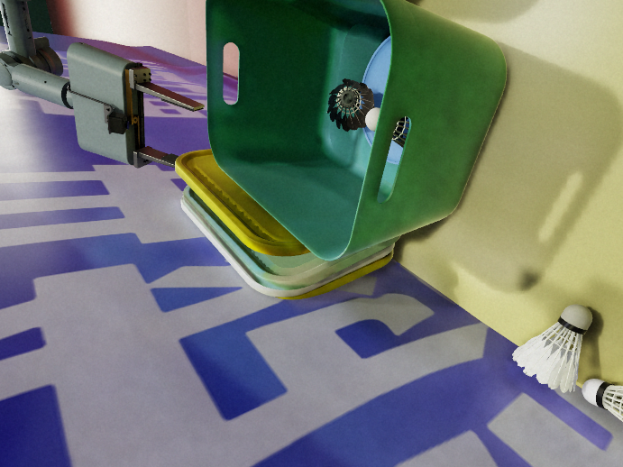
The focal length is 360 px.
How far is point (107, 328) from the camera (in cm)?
33.0
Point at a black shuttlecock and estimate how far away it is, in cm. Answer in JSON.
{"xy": [359, 121], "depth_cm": 51.0}
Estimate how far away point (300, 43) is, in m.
0.516
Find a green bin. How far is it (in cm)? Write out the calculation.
Position in the image: (278, 28)
Endpoints: (206, 66), (471, 172)
Size in pixels = √((471 - 206)² + (172 - 66)²) = 285 px
Real size ≈ 36.6 cm
Distance = focal length × real size / size in pixels = 360 × 36.6 / 285 = 46.2 cm
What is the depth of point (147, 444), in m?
0.250
